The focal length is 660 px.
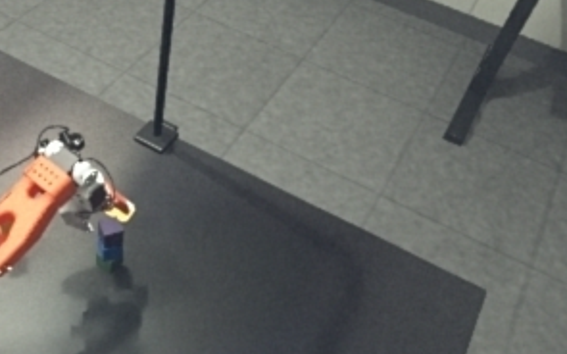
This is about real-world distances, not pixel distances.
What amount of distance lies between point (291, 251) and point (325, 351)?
0.173m

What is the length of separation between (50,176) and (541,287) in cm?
175.9

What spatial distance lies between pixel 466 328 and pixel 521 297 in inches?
44.62

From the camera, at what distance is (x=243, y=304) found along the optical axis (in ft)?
3.108

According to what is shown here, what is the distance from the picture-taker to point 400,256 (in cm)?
107.5

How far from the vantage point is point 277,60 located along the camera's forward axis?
260.1 centimetres

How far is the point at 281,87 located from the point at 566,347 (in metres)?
1.251

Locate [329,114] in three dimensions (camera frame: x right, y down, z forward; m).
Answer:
(0.156, -0.222, 2.443)

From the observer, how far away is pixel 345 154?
91.09 inches

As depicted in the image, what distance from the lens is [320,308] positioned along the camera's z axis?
973 millimetres

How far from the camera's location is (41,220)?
0.680 meters

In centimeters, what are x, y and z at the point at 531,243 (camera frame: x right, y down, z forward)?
(76.7, 21.3, 221.2)

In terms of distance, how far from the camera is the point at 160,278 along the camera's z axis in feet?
3.104

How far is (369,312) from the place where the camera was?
98.9 centimetres

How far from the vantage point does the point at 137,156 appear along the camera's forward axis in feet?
3.607

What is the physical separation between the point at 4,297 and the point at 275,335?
38.2 cm

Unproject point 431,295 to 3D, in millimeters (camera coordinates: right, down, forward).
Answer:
(219, 180, 1036)
